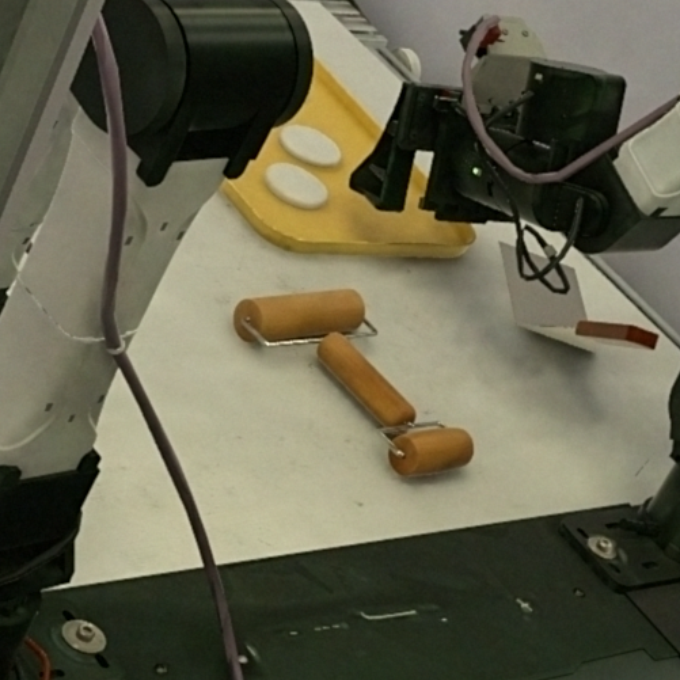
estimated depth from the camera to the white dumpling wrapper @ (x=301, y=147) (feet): 6
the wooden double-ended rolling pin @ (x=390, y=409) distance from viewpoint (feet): 5
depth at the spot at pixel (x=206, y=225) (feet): 6
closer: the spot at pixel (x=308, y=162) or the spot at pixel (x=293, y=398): spot at pixel (x=293, y=398)
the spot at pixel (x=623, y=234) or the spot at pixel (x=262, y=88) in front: spot at pixel (x=262, y=88)
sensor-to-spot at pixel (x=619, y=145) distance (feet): 5
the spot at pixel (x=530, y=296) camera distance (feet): 6
